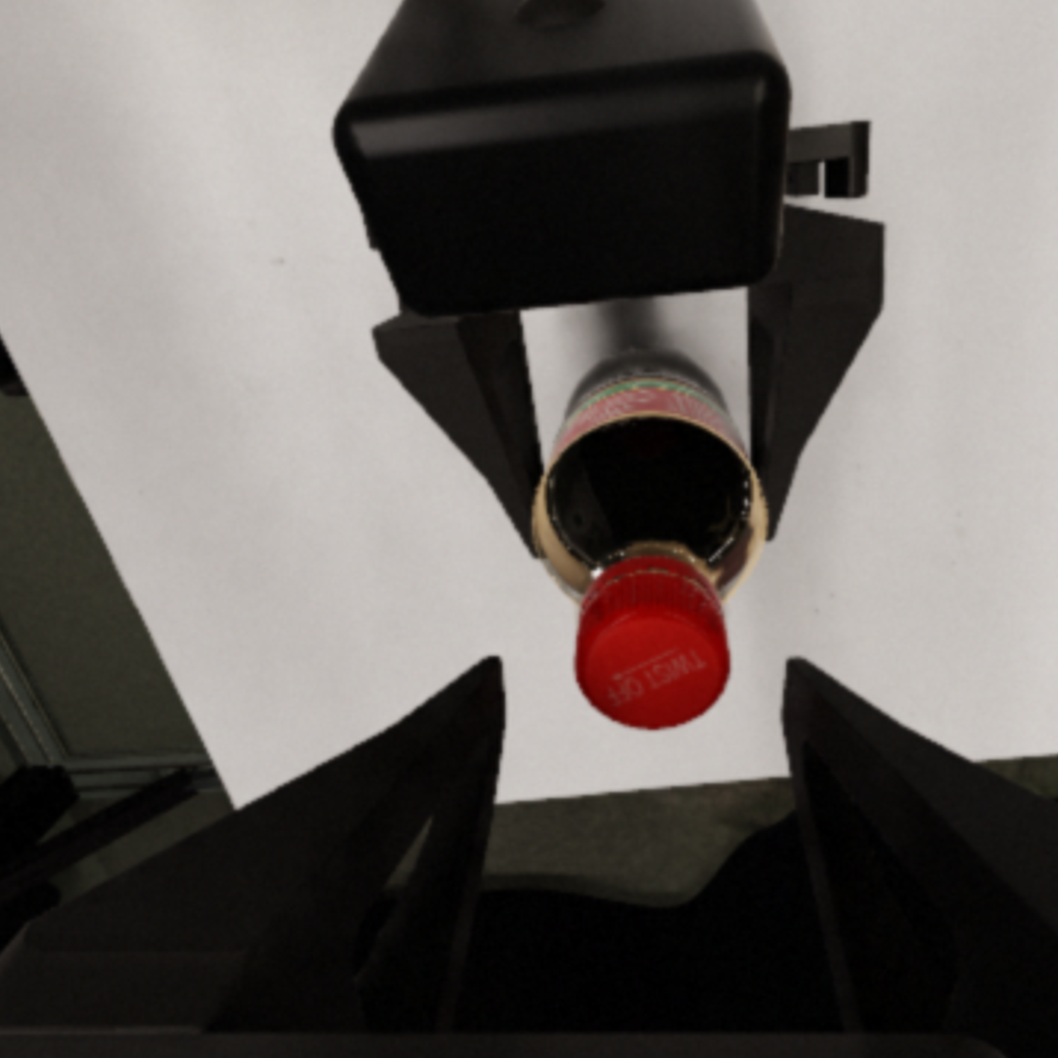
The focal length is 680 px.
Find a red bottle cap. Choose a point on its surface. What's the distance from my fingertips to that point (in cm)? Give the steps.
Where the fingertips would meet: pixel (644, 690), depth ≈ 12.4 cm
Red bottle cap: pixel (633, 622), depth ≈ 12.2 cm
Forward = object depth - fingertip depth = 12.2 - 12.4 = -0.2 cm
Right of the fingertips ≈ -0.2 cm
Down from the fingertips ≈ -1.2 cm
Distance = √(forward² + right² + down²) = √((-0.2)² + (-0.2)² + (-1.2)²) = 1.2 cm
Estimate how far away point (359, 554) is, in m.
0.302
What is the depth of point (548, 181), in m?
0.062
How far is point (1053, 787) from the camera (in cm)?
125.3
